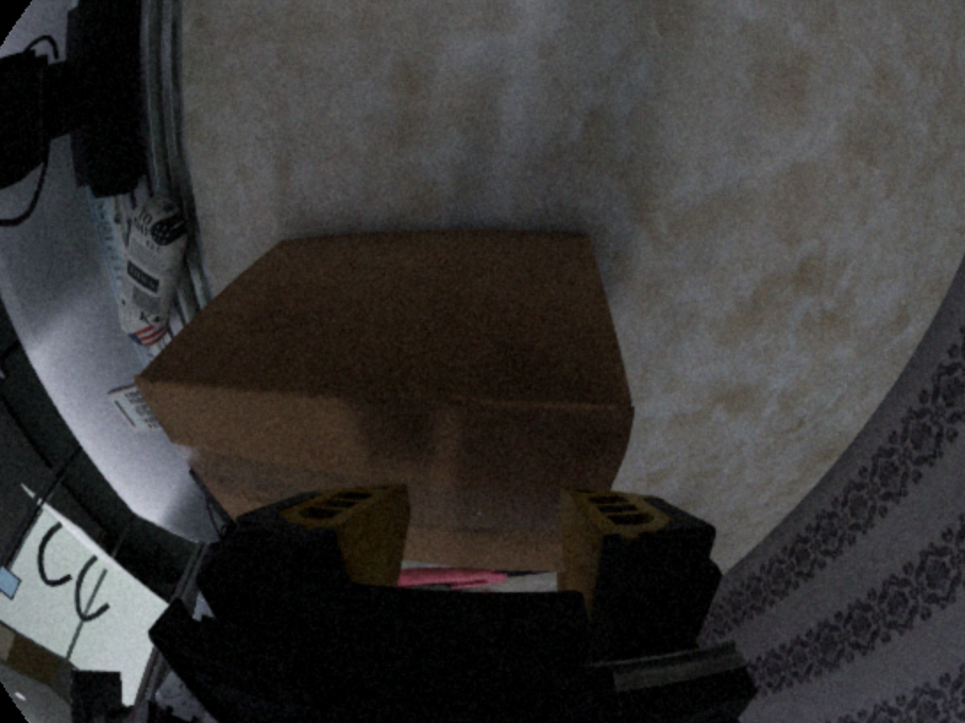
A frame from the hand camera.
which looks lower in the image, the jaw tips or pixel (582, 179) The jaw tips.
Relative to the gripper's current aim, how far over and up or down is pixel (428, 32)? Left by 39 millimeters, up by 225 millimeters.
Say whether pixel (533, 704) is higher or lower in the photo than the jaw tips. Lower.
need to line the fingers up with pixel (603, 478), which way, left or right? Right.
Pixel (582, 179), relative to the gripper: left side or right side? Right.
